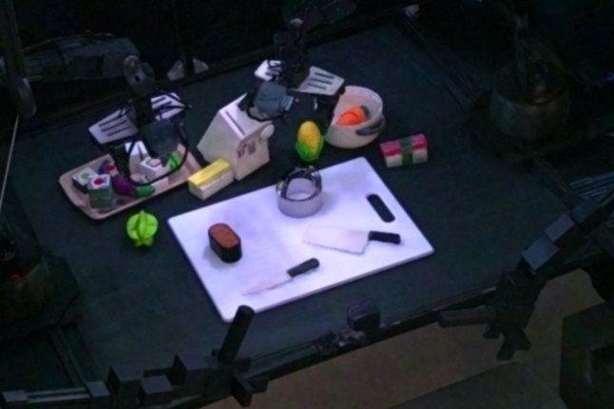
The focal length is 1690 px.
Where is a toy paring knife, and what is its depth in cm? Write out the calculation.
Pixel: (269, 283)
Opposite edges: (241, 294), (318, 261)
Size in the image = √((318 − 241)² + (294 − 261)²) = 84 px
True size ≈ 13.5 cm
Depth = focal length × true size / size in the image = 1690 × 13.5 / 84 = 271.6 cm
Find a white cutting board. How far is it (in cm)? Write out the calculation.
Pixel: (263, 220)
Opposite edges: (195, 271), (398, 203)
Size in the image = √((398 − 195)² + (271 − 203)²) = 214 px
True size ≈ 36.1 cm
Depth = focal length × true size / size in the image = 1690 × 36.1 / 214 = 285.1 cm
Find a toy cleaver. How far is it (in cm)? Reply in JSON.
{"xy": [348, 238], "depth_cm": 273.3}
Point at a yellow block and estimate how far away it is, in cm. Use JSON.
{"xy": [216, 169], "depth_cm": 286.1}
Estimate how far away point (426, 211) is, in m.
2.783
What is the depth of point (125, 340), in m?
2.620
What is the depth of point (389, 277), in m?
2.672
